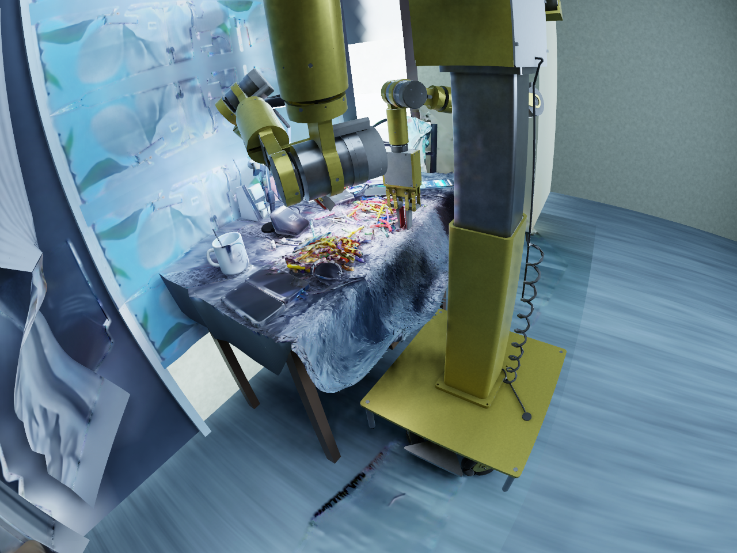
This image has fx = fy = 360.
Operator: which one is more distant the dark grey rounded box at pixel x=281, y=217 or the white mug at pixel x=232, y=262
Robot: the dark grey rounded box
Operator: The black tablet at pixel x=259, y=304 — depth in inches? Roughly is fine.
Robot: 28 inches
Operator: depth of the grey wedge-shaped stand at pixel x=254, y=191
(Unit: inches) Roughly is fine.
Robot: 43 inches
